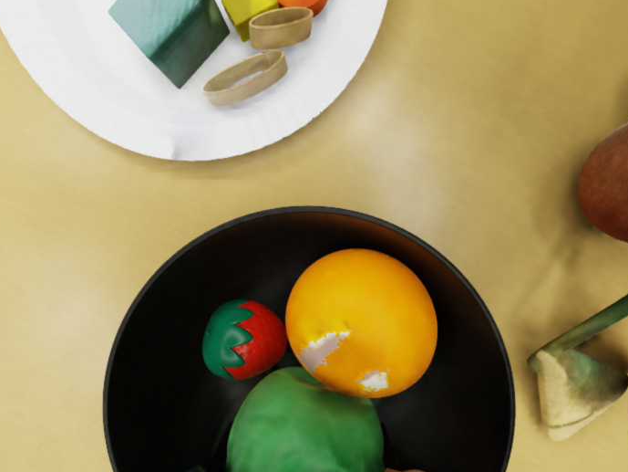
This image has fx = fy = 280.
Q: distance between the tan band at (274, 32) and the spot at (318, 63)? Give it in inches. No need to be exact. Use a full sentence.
The vector from the tan band at (274, 32) to the spot at (318, 63) has a length of 1 inch.
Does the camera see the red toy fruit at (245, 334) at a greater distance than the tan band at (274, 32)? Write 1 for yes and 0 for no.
0
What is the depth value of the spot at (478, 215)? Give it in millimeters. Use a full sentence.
The spot at (478, 215) has a depth from the camera of 174 millimeters.
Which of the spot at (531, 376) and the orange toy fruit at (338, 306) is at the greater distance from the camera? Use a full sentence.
Measured from the camera, the farther of the spot at (531, 376) and the orange toy fruit at (338, 306) is the spot at (531, 376).
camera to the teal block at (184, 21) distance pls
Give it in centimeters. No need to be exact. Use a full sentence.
The range from the camera to the teal block at (184, 21) is 15 centimeters.
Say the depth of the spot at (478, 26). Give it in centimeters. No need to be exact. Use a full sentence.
From the viewpoint of this photo, the spot at (478, 26) is 17 centimeters away.
